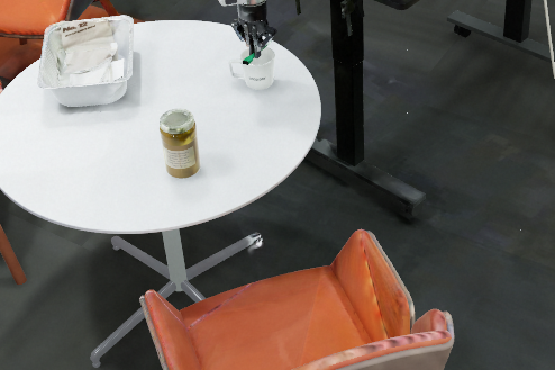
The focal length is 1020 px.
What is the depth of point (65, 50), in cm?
293.3
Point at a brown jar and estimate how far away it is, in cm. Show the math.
Pixel: (173, 144)
Edge pixels: (163, 154), (198, 148)
Apparent span = √((198 − 163)² + (154 − 148)²) = 36 px
Actual span ≈ 8.7 cm
Distance = focal length × actual span ÷ apparent span = 1020 × 8.7 ÷ 36 = 246.5 cm
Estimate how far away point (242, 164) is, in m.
2.523
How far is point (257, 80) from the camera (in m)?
2.735
